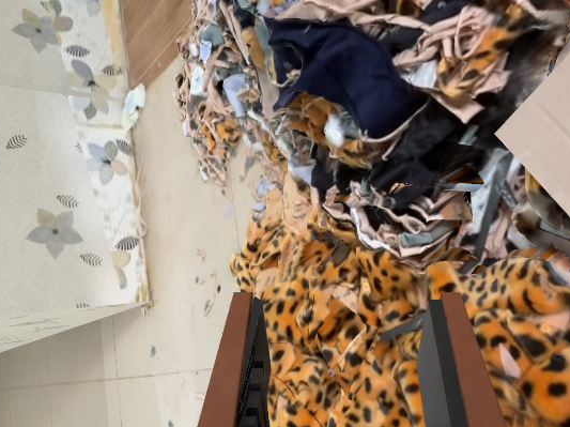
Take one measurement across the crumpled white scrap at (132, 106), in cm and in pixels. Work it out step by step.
Physical size ≈ 7.7 cm
Endpoints: (129, 119), (139, 85)
Size in the image = √((139 − 129)² + (119 − 85)²) = 35 px
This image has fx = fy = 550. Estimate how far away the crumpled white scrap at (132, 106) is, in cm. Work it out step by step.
Distance from the camera = focal length × physical size / size in the image = 550 × 7.7 / 35 = 121.0 cm
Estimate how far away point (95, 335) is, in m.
1.398
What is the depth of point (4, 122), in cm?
103.6
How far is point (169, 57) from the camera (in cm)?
108.5
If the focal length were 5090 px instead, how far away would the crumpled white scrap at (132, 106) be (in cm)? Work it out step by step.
Distance from the camera = focal length × physical size / size in the image = 5090 × 7.7 / 35 = 1119.8 cm
